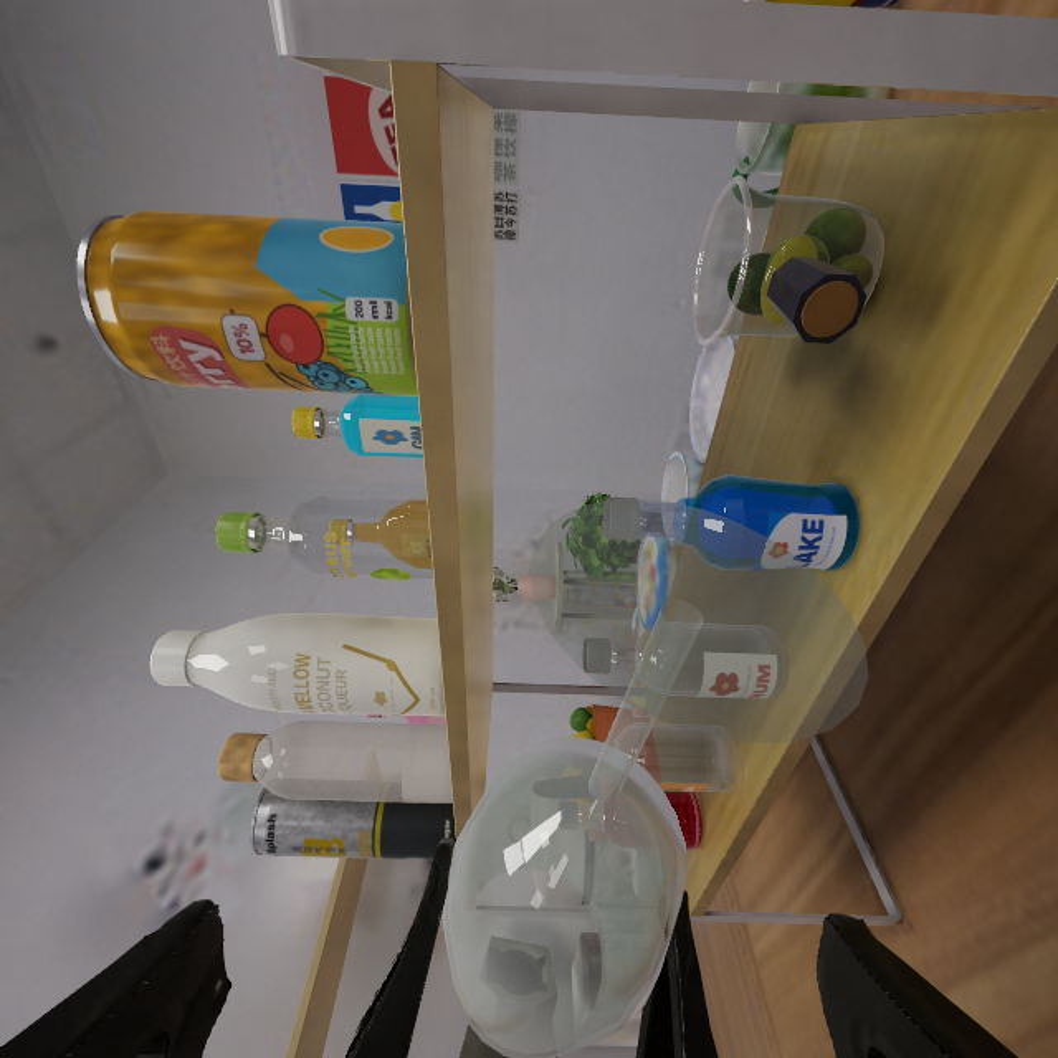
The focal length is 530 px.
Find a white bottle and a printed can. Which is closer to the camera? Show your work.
White bottle: at (382, 655), depth ≈ 27.6 cm
Printed can: at (344, 338), depth ≈ 16.7 cm
Compare the depths: 16.7 < 27.6
Closer: printed can
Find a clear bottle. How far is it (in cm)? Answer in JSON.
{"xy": [390, 756], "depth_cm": 33.6}
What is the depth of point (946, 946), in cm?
37.4
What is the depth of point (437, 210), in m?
0.134
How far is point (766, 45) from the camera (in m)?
0.116
